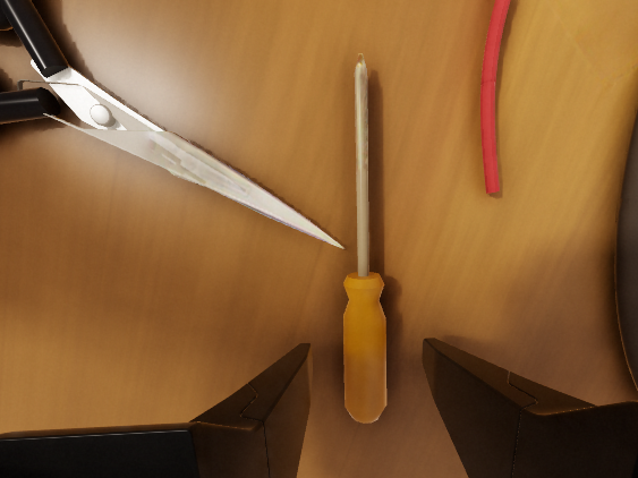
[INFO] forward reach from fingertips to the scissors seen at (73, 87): 0.9 centimetres
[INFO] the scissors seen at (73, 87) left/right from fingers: Left by 9.2 centimetres
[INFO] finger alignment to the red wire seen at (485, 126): Right by 3.9 centimetres, up by 7.9 centimetres
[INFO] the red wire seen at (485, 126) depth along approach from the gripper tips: 0.8 centimetres
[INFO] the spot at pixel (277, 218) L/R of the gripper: Left
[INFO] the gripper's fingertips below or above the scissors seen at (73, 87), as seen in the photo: Below
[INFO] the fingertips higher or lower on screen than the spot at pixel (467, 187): Lower
